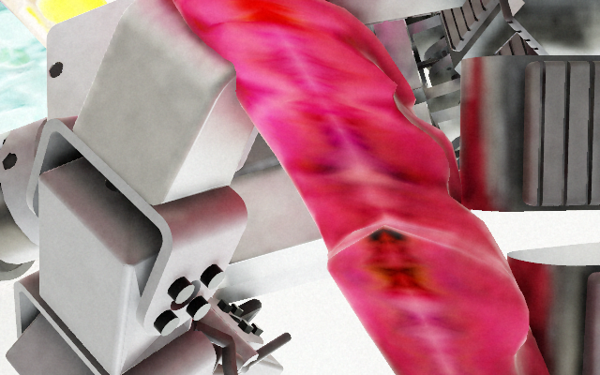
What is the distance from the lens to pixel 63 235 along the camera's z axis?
0.113 meters

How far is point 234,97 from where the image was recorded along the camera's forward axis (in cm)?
9.8

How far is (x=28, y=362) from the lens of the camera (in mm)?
138

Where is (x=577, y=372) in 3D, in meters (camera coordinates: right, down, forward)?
(0.037, 0.025, 0.094)

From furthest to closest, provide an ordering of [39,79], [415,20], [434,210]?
1. [39,79]
2. [415,20]
3. [434,210]

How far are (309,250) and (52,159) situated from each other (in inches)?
2.97

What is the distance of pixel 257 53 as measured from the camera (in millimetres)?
93

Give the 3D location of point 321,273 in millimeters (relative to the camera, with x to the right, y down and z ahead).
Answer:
(6, 24, 193)

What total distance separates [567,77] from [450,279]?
4.0cm

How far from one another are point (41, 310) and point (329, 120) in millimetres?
72

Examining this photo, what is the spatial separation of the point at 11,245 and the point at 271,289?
0.266 feet

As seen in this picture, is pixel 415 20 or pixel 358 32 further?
pixel 415 20

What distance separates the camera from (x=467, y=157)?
10.5 cm

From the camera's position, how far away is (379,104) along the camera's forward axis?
0.095 meters

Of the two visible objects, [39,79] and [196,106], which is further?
[39,79]

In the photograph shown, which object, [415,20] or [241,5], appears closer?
[241,5]

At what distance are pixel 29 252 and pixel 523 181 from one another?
0.164 m

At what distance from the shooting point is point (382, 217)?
89 millimetres

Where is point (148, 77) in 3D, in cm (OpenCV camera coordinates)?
(-2.2, -1.6, 9.9)

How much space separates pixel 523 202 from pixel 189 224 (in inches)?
1.93

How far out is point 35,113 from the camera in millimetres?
1328

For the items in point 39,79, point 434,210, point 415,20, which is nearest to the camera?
point 434,210

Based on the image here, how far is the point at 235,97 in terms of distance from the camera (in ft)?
0.321
